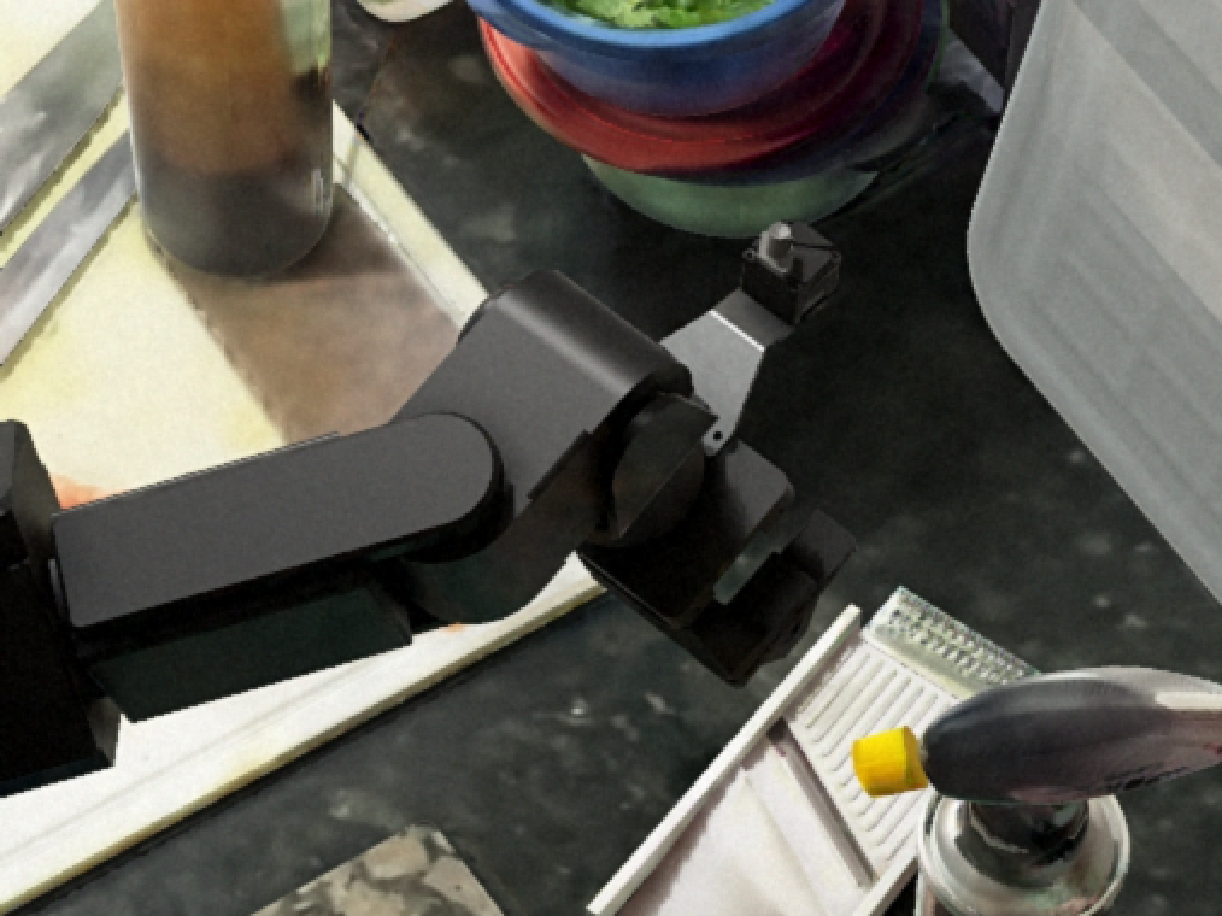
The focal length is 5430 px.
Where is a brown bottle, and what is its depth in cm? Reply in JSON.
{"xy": [244, 102], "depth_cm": 211.1}
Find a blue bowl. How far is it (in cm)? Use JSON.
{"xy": [618, 54], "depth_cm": 206.5}
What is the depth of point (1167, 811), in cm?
210.4
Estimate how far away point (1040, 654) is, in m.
2.14
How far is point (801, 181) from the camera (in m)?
2.18
